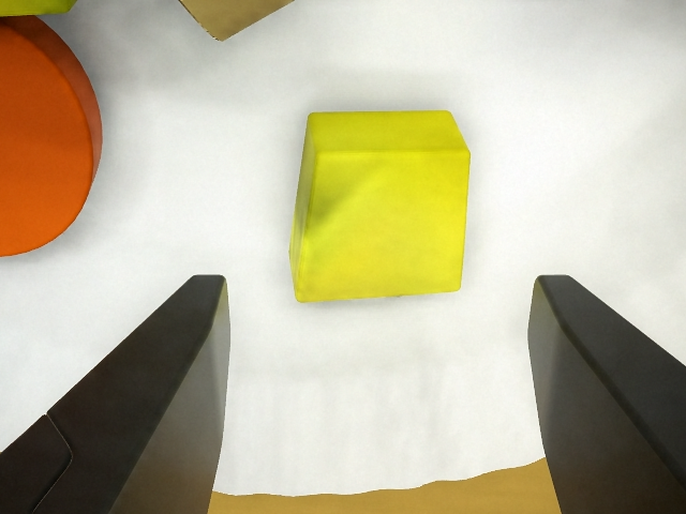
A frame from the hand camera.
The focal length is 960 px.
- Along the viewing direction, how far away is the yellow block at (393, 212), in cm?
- 13.7 centimeters.
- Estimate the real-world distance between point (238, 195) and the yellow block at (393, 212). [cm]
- 2.8 centimeters.
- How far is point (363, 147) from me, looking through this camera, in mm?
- 133 millimeters.
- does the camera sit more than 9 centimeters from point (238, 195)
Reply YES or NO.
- YES.
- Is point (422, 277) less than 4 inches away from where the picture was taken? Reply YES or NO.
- NO.
